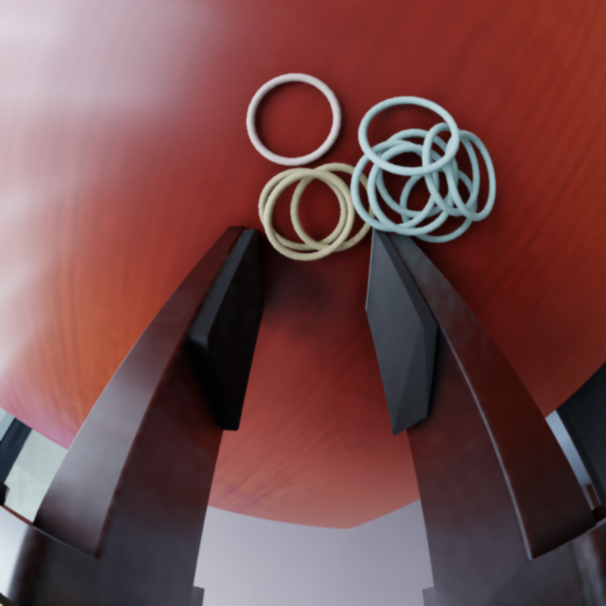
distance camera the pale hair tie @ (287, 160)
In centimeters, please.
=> Roughly 6.0 cm
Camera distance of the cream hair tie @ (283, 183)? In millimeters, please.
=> Roughly 57 mm
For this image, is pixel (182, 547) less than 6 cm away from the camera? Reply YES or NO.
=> YES
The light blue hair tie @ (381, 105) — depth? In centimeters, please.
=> Roughly 5.1 cm
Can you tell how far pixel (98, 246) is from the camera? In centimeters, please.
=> Roughly 7.3 cm
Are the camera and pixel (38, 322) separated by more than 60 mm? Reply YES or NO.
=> YES
